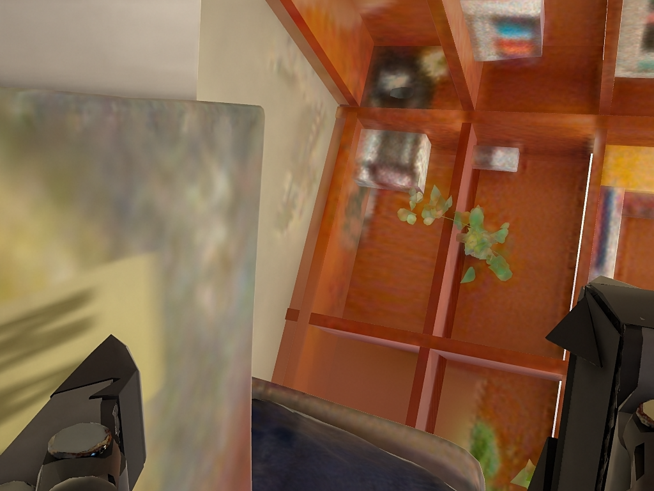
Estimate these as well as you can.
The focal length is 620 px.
In camera coordinates, point 214,162 has a depth of 0.201 m.
In this image, the depth of point 273,215 is roughly 2.022 m.
The distance from the camera to point 60,84 is 0.166 m.
